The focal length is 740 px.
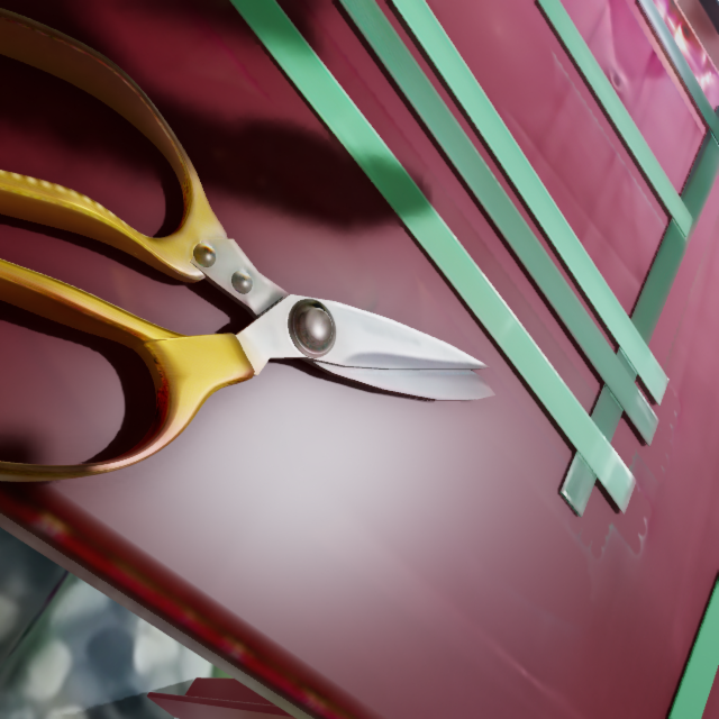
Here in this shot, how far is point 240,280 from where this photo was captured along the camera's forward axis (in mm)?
187

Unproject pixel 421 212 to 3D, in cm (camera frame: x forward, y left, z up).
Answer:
(24.5, -2.1, 4.9)

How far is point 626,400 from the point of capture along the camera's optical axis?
301mm

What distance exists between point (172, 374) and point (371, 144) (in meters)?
0.110

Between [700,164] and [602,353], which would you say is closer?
[602,353]

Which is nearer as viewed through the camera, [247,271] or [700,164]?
[247,271]

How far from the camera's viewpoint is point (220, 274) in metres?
0.185

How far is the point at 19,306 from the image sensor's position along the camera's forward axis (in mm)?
156

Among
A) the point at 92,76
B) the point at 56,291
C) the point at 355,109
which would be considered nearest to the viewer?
the point at 56,291

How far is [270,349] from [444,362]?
0.217ft

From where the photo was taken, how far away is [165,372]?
16.7 centimetres

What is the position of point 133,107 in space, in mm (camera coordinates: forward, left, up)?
(177, 55, 61)

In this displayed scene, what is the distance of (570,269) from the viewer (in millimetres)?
294

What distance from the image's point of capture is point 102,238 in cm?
16.9

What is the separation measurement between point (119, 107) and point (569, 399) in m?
0.184

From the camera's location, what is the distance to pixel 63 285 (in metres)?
0.151

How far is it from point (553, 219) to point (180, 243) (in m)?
0.168
